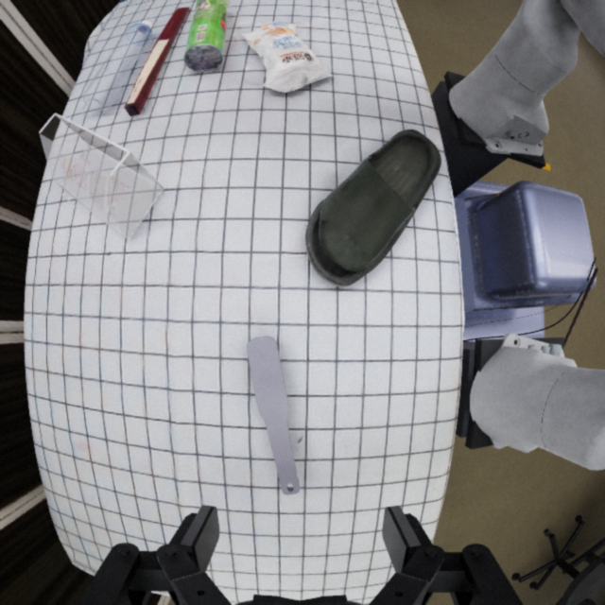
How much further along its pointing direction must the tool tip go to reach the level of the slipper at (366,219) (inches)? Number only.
8.1
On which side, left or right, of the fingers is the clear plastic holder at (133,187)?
left
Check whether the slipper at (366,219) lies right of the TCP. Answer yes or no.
Yes.
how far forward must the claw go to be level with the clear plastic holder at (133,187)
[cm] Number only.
18.6
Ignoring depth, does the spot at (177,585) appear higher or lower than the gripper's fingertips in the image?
Lower.
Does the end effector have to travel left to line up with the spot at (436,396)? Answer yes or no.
No.
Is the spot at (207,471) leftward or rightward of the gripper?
left
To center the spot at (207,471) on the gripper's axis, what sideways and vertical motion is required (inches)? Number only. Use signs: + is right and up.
(-5.3, -4.3)
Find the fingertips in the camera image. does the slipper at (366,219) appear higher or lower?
Higher.
